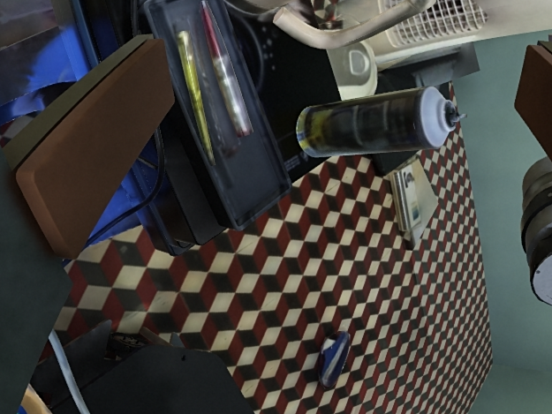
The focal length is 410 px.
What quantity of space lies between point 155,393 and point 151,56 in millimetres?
780

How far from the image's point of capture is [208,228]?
0.44 m

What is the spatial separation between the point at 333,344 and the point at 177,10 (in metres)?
1.35

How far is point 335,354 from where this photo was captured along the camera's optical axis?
1.47 m

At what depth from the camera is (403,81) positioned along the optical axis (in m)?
1.61

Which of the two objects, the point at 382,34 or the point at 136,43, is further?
the point at 382,34

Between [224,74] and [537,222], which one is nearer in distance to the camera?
[537,222]

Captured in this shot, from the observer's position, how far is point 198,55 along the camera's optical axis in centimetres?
39.8

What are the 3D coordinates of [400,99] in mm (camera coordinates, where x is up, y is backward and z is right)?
(114, -413, 132)

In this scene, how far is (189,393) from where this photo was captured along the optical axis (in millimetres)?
768

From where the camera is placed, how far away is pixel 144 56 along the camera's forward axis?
0.07 meters

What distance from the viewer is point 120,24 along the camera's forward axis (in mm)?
357

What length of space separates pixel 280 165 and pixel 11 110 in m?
0.65

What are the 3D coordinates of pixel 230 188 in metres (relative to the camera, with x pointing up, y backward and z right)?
(0.019, -0.435, -0.049)

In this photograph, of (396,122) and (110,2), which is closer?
(110,2)

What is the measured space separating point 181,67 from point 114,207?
0.987 feet

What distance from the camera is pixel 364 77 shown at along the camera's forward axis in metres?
1.28
